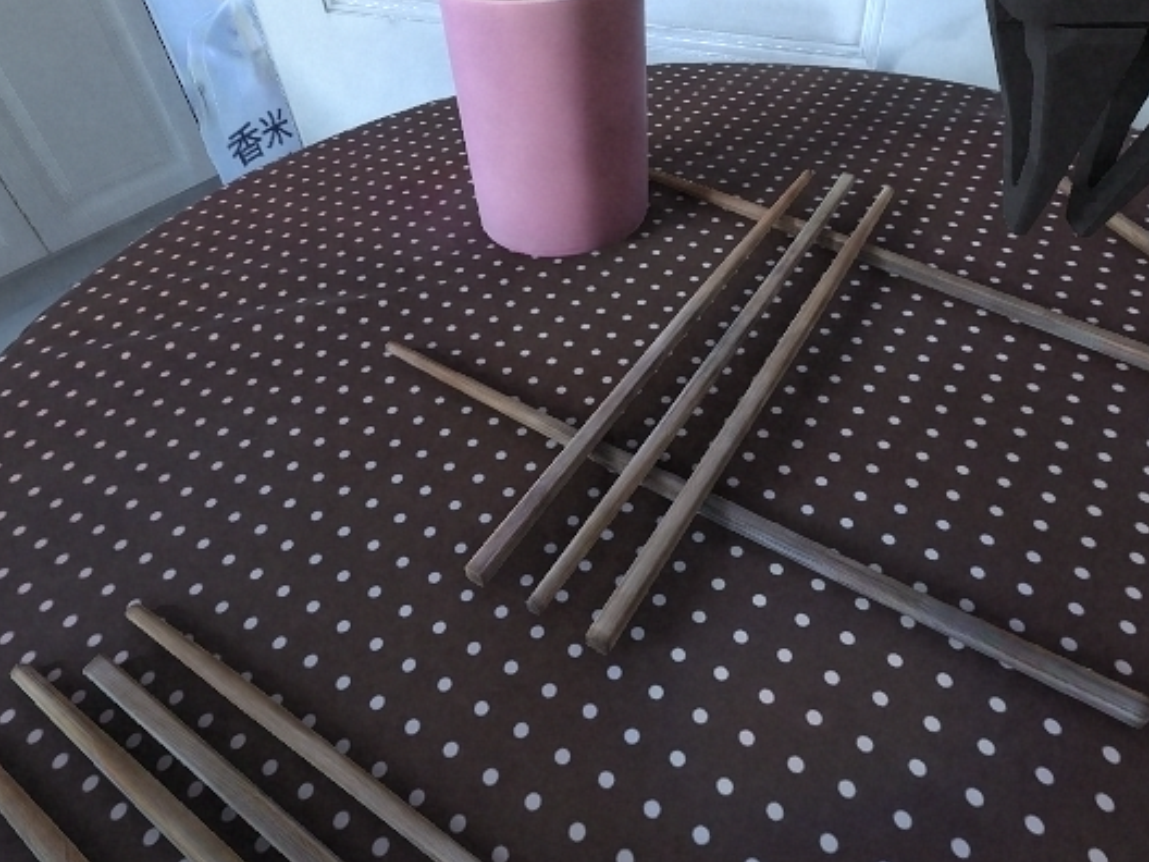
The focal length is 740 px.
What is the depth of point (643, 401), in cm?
26.5
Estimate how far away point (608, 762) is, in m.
0.18
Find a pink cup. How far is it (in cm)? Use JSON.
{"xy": [536, 101], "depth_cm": 28.8}
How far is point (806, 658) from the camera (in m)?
0.19
